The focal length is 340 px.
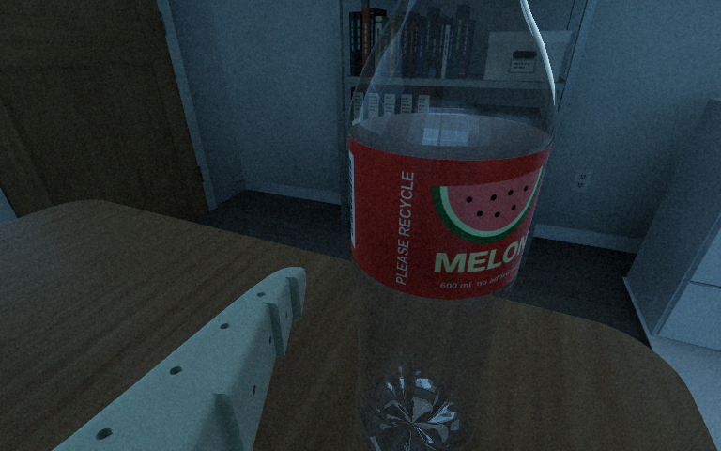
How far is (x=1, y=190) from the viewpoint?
119.5 cm

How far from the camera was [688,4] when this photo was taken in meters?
1.23

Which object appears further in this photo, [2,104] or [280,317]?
[2,104]

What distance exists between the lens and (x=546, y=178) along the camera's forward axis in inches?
53.16

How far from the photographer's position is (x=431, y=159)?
85 mm

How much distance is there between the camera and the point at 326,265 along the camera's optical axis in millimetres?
336

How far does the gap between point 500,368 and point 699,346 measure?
4.465 feet

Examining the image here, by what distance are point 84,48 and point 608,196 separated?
2.39 meters

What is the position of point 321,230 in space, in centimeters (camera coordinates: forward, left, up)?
(189.8, 22.1, -2.9)

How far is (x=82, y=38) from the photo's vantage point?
133.7 centimetres

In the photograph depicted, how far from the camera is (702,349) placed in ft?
3.58

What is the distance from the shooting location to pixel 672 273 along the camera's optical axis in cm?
108.2

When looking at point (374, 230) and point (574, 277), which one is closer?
point (374, 230)

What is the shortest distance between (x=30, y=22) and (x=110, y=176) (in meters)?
0.61

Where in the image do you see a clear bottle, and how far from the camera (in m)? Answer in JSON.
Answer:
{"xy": [484, 73], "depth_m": 0.078}

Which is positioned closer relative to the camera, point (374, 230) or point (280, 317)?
point (280, 317)

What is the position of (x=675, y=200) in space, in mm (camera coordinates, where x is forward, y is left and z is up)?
(1152, -1083, 86)

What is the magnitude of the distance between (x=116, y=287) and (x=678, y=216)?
151.7 centimetres
